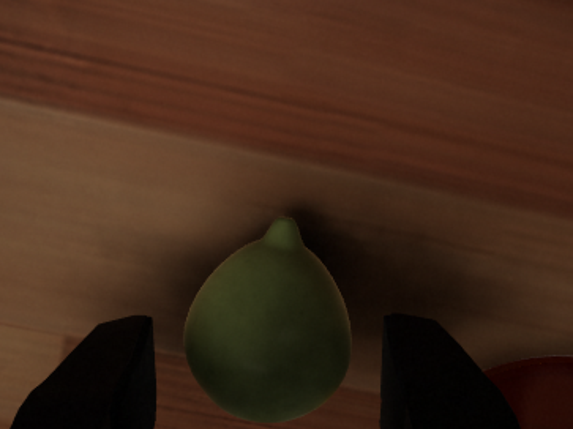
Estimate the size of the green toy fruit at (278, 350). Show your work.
True size: about 3.4 cm
Edges: (221, 264), (317, 408)
Size in pixels = sqrt((317 - 221)^2 + (408 - 264)^2) = 173 px
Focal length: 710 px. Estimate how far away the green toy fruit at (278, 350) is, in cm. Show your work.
Distance from the camera = focal length * true size / size in pixels = 710 * 3.4 / 173 = 14.0 cm
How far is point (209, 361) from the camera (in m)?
0.138
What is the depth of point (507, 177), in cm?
15.6
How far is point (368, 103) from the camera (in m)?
0.150
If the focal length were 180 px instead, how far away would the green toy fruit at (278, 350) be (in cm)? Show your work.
Distance from the camera = focal length * true size / size in pixels = 180 * 3.4 / 173 = 3.5 cm
